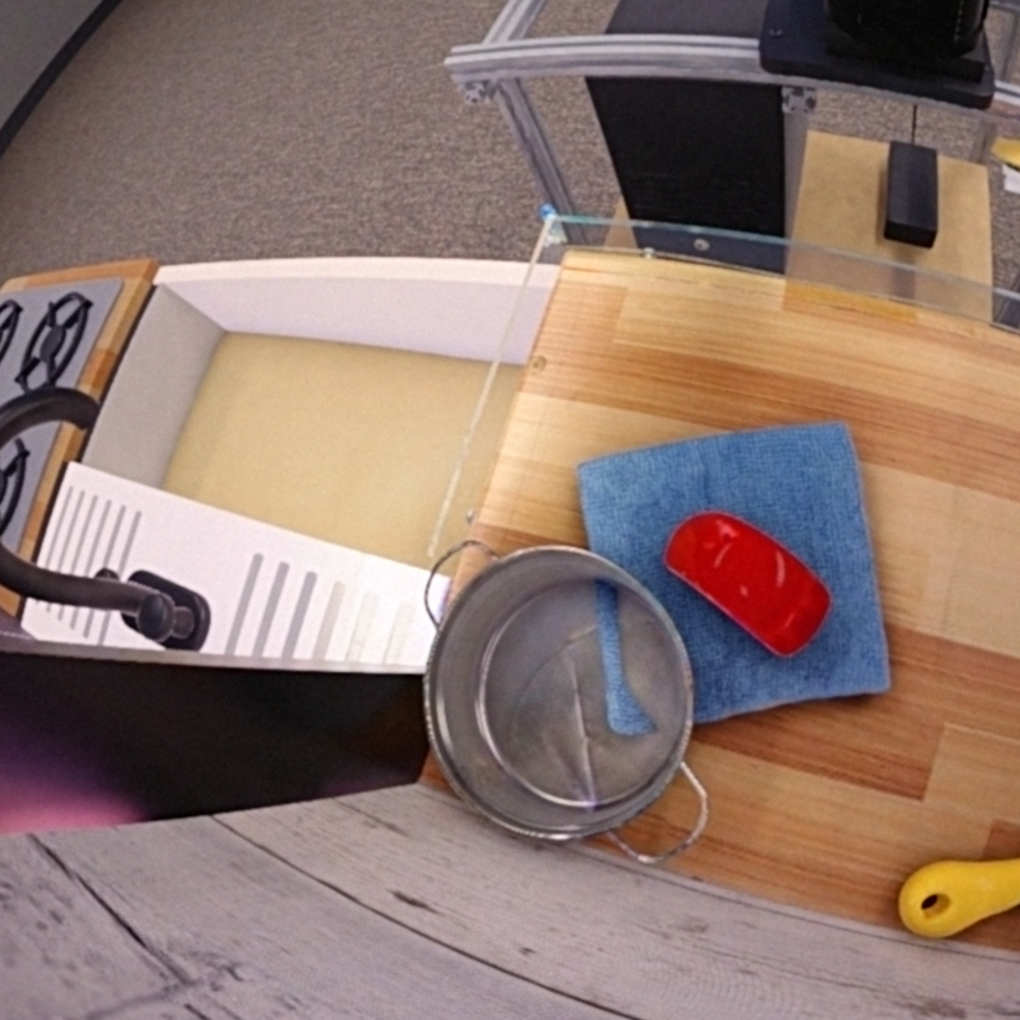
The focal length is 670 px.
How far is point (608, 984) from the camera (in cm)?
12.4
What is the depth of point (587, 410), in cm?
27.3
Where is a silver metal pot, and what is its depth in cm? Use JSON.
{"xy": [515, 616], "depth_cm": 25.8}
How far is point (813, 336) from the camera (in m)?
0.25
